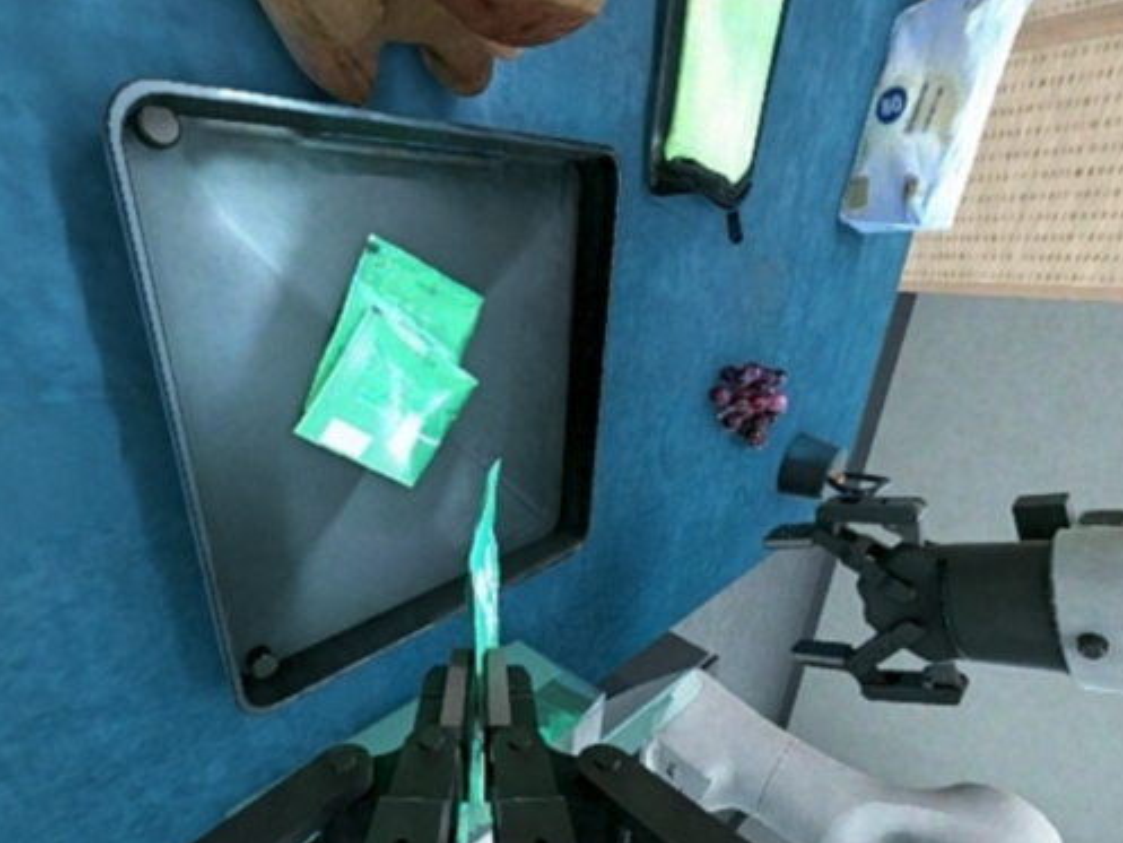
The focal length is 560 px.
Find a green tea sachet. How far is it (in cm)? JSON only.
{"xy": [428, 301], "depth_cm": 31.0}
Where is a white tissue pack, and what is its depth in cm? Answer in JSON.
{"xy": [961, 57], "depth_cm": 55.9}
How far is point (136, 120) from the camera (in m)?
0.198
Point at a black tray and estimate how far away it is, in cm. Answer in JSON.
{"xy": [213, 177], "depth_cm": 22.7}
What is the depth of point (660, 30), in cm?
37.5
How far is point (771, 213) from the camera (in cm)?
54.5
